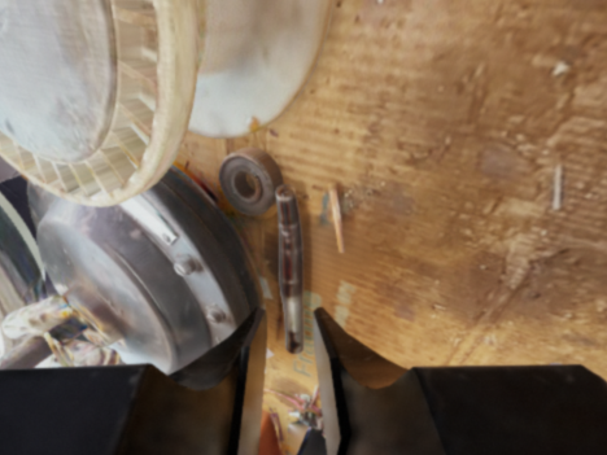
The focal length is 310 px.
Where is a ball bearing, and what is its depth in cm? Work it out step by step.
Position in the image: (263, 171)
Edge pixels: (236, 150), (266, 211)
Apparent size = √((266 − 236)² + (211 − 150)²) = 68 px
Actual size ≈ 3.5 cm
Depth = focal length × actual size / apparent size = 310 × 3.5 / 68 = 16.0 cm
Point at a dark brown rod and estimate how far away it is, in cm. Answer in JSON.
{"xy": [292, 236], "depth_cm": 17.1}
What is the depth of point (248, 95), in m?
0.144
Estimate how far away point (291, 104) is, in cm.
14.0
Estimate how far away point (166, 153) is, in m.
0.080
